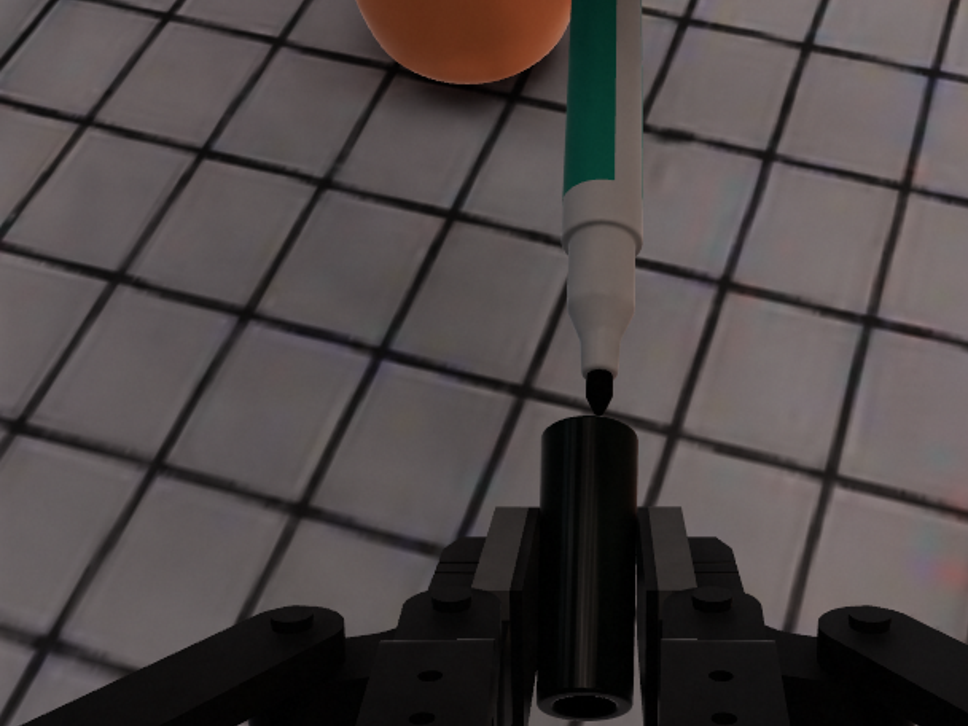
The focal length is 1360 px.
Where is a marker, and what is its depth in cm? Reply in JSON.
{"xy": [596, 8], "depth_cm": 25.9}
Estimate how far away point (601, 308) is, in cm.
22.5
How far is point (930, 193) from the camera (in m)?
0.371
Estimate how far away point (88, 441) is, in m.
0.326
